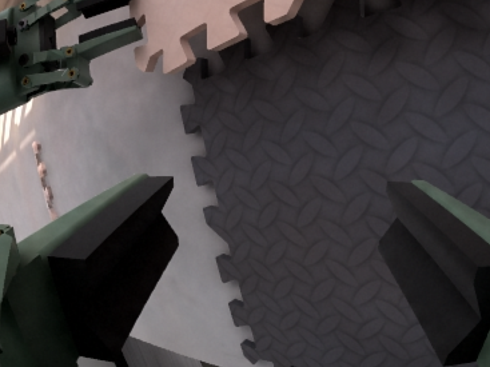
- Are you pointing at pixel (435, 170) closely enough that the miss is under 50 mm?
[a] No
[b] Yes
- [a] No
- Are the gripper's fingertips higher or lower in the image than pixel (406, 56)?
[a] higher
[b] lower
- [b] lower
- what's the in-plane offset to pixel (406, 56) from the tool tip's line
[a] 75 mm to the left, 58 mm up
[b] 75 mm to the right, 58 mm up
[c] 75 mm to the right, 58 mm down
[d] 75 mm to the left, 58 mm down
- [b] 75 mm to the right, 58 mm up
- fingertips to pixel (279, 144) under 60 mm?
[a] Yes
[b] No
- [b] No
